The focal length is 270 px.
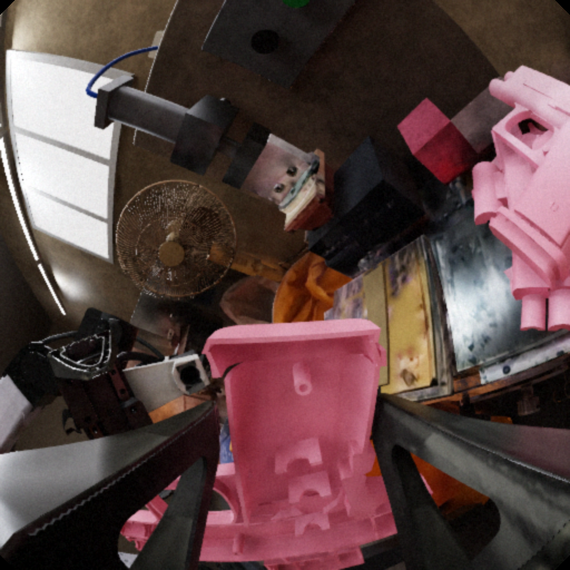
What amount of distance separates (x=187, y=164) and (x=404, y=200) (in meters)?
0.185

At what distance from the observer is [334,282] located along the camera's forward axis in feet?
2.424

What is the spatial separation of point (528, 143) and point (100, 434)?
1.284ft

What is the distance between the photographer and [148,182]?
999mm

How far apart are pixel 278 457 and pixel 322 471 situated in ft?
0.072

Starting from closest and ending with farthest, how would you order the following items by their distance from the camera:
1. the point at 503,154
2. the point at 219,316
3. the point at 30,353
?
the point at 503,154 < the point at 30,353 < the point at 219,316

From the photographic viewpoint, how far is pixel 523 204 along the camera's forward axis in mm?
82

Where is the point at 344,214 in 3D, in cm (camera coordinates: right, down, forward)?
(5.0, -6.0, 21.9)

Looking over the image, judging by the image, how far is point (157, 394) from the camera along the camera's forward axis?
232mm

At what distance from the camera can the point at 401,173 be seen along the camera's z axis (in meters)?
0.220

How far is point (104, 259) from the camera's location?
1.487m

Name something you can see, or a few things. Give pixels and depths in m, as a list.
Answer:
- fan (173, 259): 0.817 m

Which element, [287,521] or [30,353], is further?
[30,353]

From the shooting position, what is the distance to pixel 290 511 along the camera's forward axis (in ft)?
0.270

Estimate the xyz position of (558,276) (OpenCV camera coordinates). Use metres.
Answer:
(0.115, -0.004, 0.072)

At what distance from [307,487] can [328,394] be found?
38mm

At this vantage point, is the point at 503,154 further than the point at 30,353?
No

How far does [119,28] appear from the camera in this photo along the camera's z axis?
0.454m
